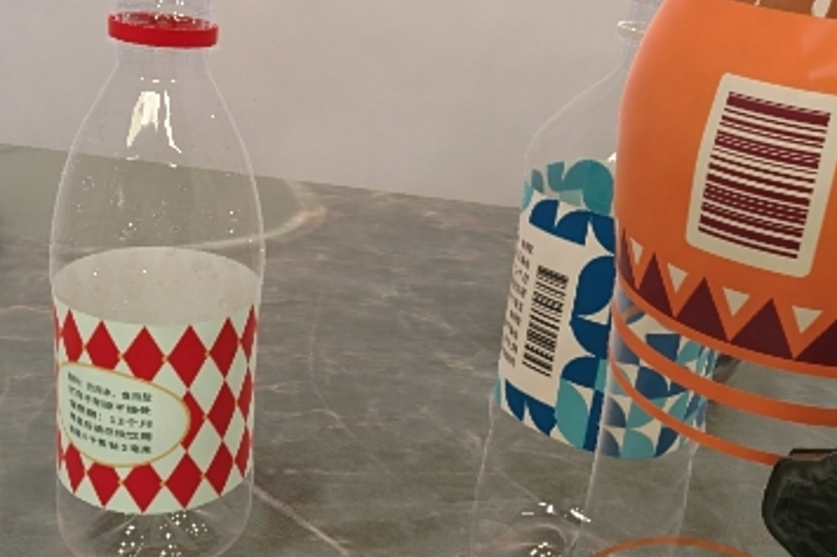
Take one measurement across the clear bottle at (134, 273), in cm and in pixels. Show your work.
Actual size ≈ 5.7 cm
Opposite edges: (49, 273), (262, 273)
Apparent size = 262 - 49 = 213 px
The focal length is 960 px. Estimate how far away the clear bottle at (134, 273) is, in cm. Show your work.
Distance from the camera = focal length * actual size / apparent size = 960 * 5.7 / 213 = 25.7 cm
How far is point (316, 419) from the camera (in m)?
0.39
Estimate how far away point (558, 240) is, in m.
0.25
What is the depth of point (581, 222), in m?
0.25
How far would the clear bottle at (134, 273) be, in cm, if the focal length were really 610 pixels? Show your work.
Distance from the camera = focal length * actual size / apparent size = 610 * 5.7 / 213 = 16.3 cm
